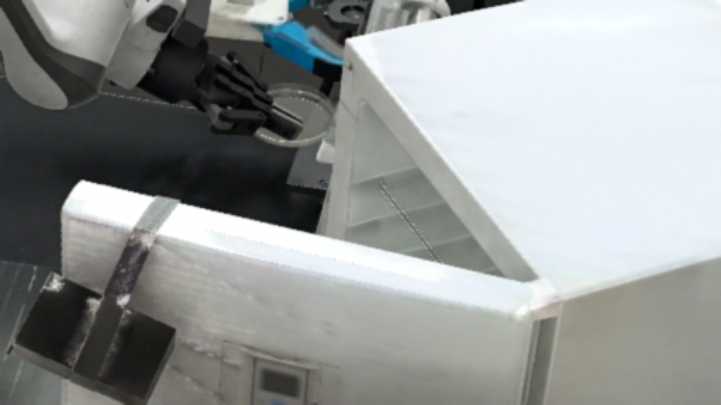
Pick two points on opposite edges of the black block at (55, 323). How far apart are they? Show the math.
Real size ≈ 4.3 cm
Opposite edges: (28, 312), (85, 336)
Size in pixels = sqrt((85 - 28)^2 + (336 - 312)^2) = 62 px
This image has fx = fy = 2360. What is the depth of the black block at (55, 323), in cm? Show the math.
Distance = focal length * real size / size in pixels = 2360 * 4.3 / 62 = 163.7 cm
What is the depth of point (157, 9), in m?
2.295
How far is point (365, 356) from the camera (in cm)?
164.0
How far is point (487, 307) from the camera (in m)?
1.595
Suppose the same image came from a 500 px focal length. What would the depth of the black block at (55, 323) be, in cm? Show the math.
Distance = focal length * real size / size in pixels = 500 * 4.3 / 62 = 34.7 cm
